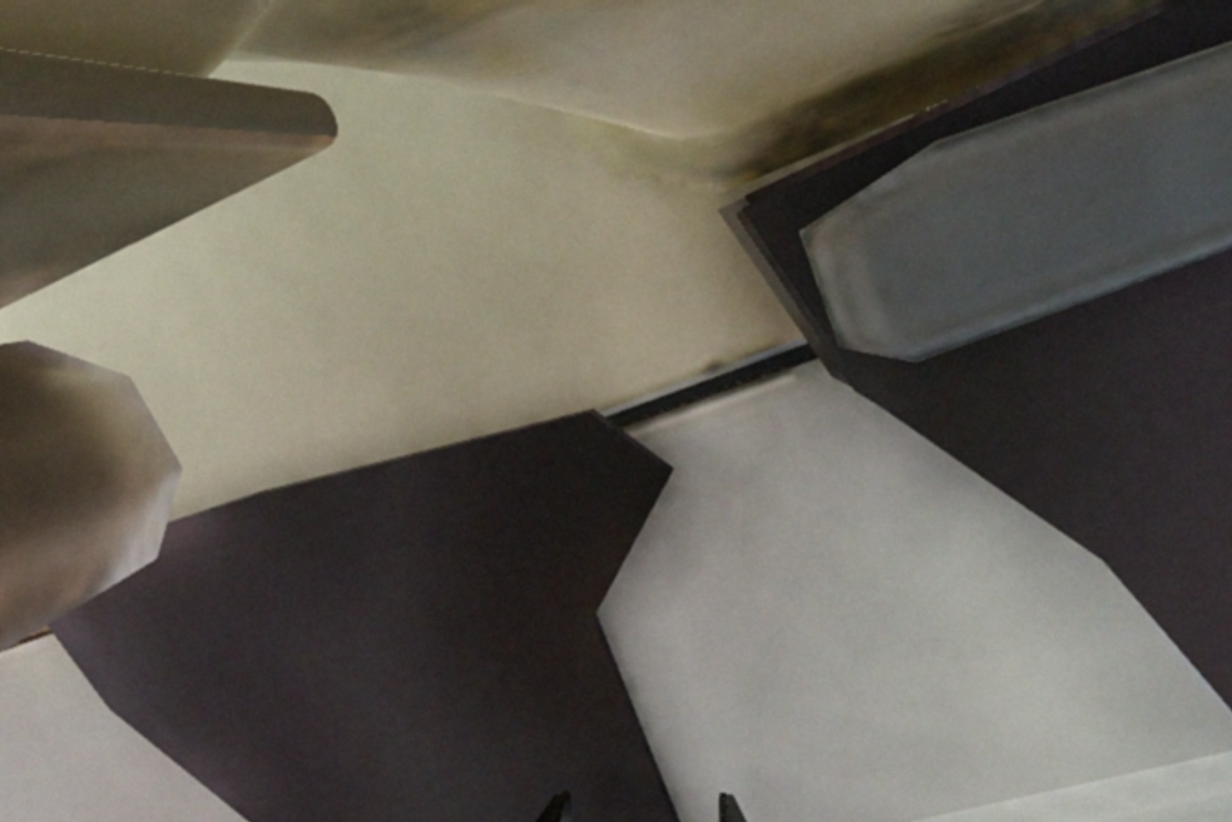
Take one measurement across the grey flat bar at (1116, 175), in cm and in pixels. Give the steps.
Real size ~ 1.9 cm
Endpoints: (1086, 90), (1152, 277)
Size in the image = sqrt((1152 - 1086)**2 + (277 - 90)**2) = 198 px
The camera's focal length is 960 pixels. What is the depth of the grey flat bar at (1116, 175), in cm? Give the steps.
Distance = focal length * real size / size in the image = 960 * 1.9 / 198 = 9.2 cm
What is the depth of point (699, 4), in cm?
6.5
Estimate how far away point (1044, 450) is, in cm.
13.0
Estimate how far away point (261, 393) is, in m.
0.17
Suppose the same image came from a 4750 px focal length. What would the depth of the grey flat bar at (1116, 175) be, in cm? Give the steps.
Distance = focal length * real size / size in the image = 4750 * 1.9 / 198 = 45.6 cm
